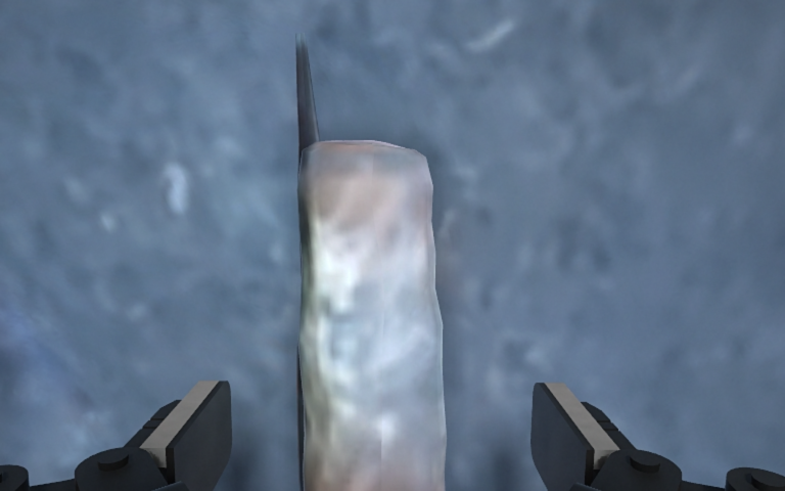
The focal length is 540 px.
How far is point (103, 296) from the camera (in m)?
0.179
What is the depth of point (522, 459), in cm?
19.3
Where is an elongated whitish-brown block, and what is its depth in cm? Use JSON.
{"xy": [362, 372], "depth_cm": 16.4}
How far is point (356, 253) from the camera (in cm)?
16.3
